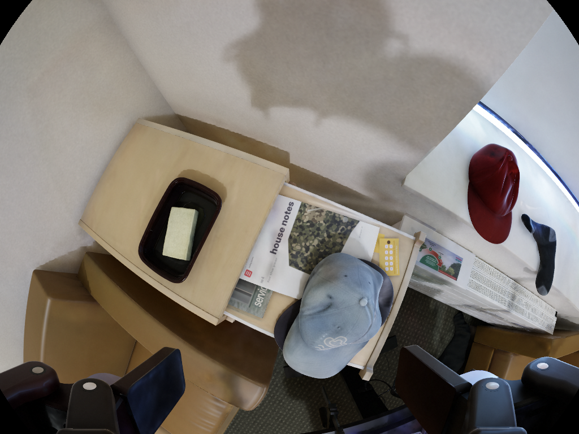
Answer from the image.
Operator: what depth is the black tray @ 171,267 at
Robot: 48.6 centimetres
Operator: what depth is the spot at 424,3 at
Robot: 14.1 centimetres
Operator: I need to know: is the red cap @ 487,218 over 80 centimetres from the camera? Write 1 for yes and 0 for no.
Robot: 0
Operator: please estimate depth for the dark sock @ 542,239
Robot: 40.1 centimetres
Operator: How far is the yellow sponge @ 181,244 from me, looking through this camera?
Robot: 47.2 centimetres
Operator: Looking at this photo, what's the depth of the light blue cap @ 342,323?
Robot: 38.3 centimetres
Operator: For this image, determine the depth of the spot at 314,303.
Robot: 41.6 centimetres
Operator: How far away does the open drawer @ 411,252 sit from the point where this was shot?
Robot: 51.1 centimetres
